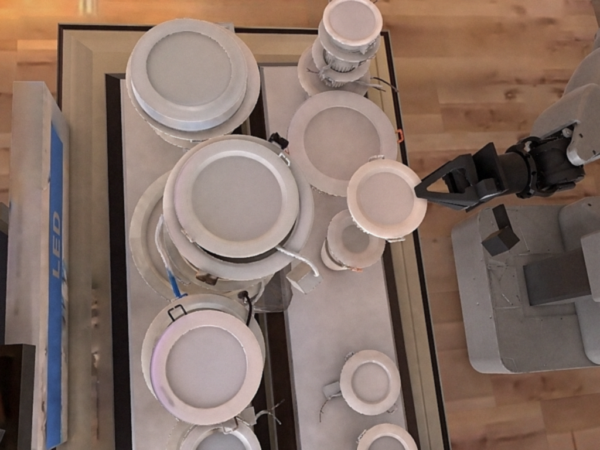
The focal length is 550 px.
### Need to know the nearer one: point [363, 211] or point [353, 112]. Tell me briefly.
Looks like point [363, 211].

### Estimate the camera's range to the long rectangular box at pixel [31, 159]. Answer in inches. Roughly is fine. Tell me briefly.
31 inches from the camera.

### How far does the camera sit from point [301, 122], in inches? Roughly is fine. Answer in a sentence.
That's 33 inches.

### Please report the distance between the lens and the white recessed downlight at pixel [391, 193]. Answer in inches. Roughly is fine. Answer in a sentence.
I'd estimate 28 inches.

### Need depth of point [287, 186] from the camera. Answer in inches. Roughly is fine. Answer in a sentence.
I'd say 25 inches.

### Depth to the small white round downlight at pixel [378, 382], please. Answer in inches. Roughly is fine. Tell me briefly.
Approximately 32 inches.

